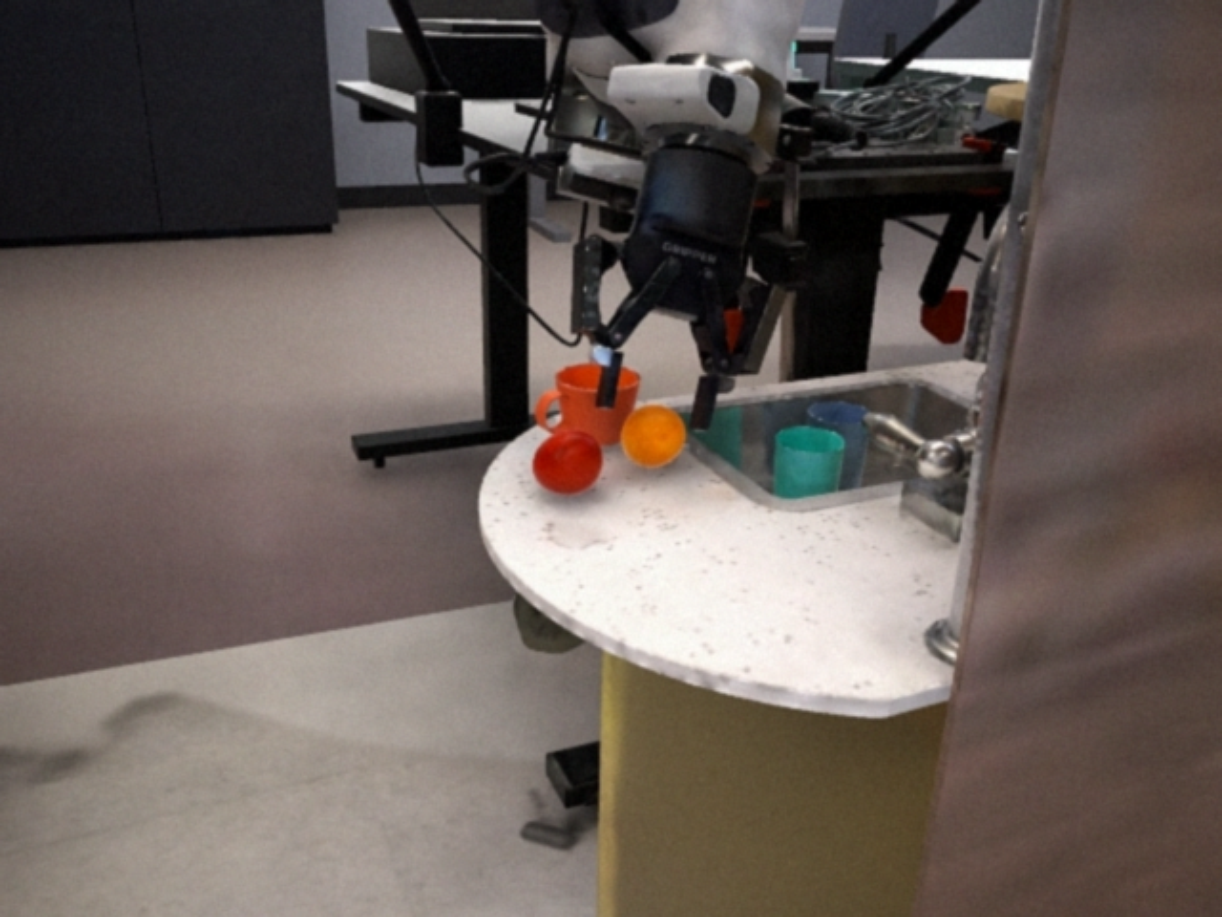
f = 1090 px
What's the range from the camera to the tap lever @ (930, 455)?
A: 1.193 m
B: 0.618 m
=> B: 0.618 m
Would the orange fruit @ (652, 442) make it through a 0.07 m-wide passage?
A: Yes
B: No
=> A: Yes
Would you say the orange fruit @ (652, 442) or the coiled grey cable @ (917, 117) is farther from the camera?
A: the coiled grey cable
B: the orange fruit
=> A: the coiled grey cable
